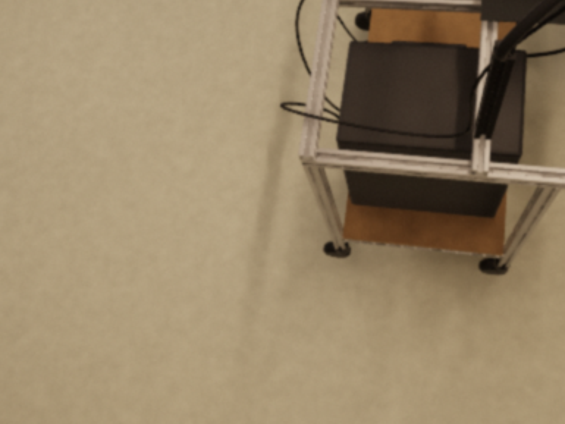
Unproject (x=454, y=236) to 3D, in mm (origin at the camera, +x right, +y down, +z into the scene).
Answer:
(298, 43, 1181)

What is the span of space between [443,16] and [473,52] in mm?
392

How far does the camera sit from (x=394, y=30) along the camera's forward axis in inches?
51.82

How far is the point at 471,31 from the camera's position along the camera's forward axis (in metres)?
1.29

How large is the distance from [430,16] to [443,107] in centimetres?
45.1

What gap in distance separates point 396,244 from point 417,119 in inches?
12.86

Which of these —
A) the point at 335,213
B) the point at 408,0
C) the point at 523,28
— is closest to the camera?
the point at 523,28

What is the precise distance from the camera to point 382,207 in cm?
121.8

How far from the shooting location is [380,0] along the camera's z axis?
0.92 metres

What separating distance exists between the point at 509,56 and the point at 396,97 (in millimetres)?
320

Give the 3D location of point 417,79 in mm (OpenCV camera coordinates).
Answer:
(190, -185, 951)

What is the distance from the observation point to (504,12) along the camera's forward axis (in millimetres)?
842

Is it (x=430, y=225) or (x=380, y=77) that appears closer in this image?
(x=380, y=77)

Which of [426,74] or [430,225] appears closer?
[426,74]

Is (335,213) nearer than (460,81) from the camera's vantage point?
No

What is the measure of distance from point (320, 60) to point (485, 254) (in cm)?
49.8

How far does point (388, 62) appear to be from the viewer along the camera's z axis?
96.6cm

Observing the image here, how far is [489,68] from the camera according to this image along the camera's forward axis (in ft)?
2.18

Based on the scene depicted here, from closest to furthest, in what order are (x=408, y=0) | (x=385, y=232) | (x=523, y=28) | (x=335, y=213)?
(x=523, y=28)
(x=408, y=0)
(x=335, y=213)
(x=385, y=232)

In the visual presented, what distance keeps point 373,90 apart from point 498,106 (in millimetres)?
260

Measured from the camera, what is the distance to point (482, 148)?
2.683 feet

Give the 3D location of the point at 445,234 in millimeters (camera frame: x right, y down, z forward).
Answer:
(283, 38, 1185)

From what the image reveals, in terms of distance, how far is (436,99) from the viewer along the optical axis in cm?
93.8
